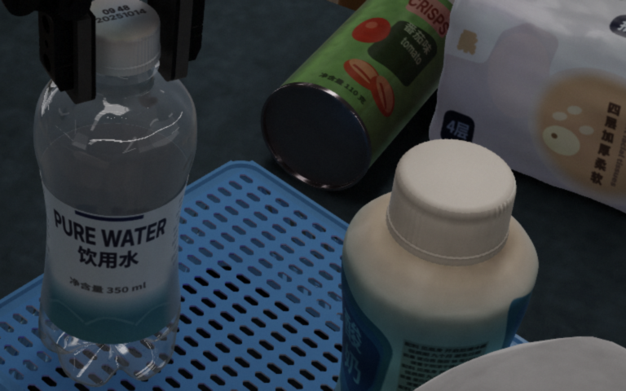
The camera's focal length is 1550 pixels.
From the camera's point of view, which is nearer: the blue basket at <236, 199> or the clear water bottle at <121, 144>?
The clear water bottle is the nearer one.

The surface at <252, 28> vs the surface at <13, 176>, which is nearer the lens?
The surface at <13, 176> sits closer.

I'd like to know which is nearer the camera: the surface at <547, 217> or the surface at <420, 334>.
The surface at <420, 334> is closer to the camera.

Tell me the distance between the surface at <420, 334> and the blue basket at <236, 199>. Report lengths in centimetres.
They're about 25.9cm apart.

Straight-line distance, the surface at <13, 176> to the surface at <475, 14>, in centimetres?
roughly 28.0cm

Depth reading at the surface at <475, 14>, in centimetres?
Around 88.1cm.

